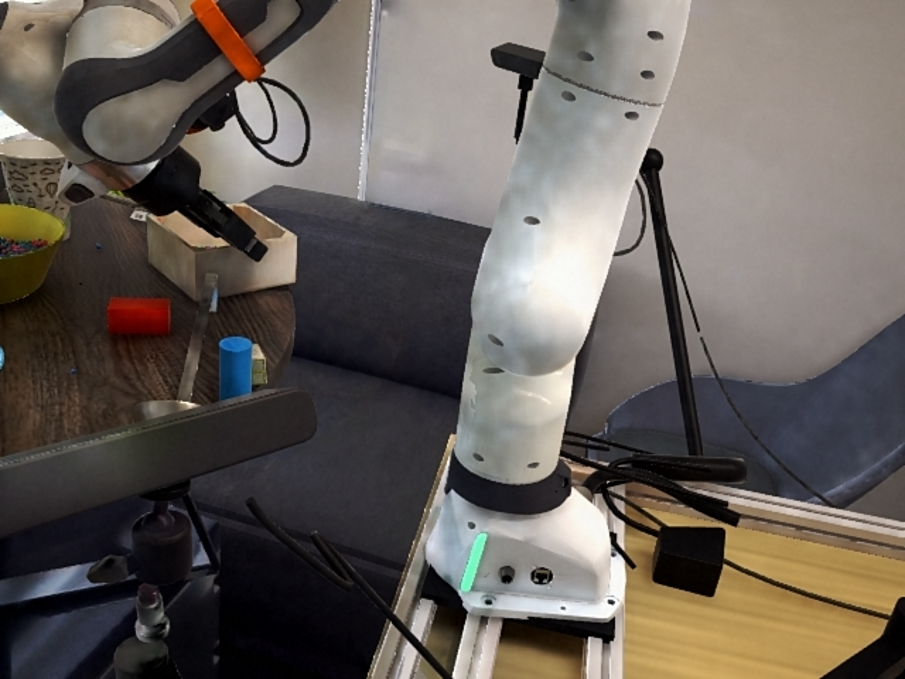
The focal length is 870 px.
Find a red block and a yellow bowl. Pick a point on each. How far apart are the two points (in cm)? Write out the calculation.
Red block: at (125, 317), depth ~ 89.7 cm
Yellow bowl: at (28, 273), depth ~ 92.0 cm
Difference in the image plane ~ 12.0 cm
Depth difference = 92.0 - 89.7 = 2.3 cm
Total distance = sqrt(difference in the image plane**2 + depth difference**2) = sqrt(12.0**2 + 2.3**2) = 12.2 cm
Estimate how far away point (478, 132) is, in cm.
214.8
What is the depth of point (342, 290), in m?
2.13
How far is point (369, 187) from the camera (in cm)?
228.8
